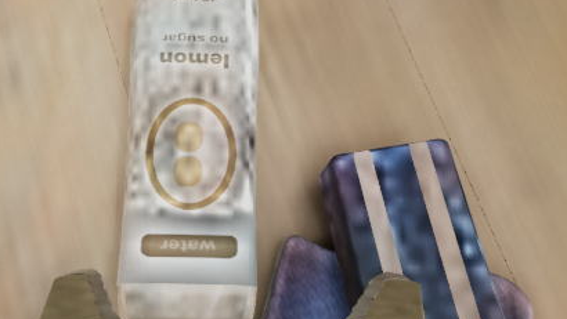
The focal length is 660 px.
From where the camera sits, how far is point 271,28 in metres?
0.36

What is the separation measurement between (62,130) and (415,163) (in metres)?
0.17

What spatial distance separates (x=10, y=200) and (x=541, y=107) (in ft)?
0.92

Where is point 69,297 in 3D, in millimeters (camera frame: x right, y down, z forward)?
(-57, 37, 177)

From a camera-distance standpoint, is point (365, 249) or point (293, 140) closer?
point (365, 249)

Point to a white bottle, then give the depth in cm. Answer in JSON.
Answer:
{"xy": [201, 216], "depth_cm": 27.2}

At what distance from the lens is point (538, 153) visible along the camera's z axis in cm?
35.9

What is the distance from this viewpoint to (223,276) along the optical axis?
0.27 meters

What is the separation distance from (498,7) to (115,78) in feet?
0.71

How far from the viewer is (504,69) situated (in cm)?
36.9

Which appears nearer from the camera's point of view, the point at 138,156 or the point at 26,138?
the point at 138,156

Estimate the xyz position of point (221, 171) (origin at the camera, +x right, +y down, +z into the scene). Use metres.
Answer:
(-0.026, 0.005, 0.278)

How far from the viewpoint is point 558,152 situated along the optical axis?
0.36 meters

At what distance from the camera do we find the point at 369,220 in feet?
0.94

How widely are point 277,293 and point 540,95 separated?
0.18 m

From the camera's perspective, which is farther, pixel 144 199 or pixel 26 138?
pixel 26 138

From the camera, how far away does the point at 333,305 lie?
309 mm

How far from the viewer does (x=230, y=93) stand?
28.7 centimetres
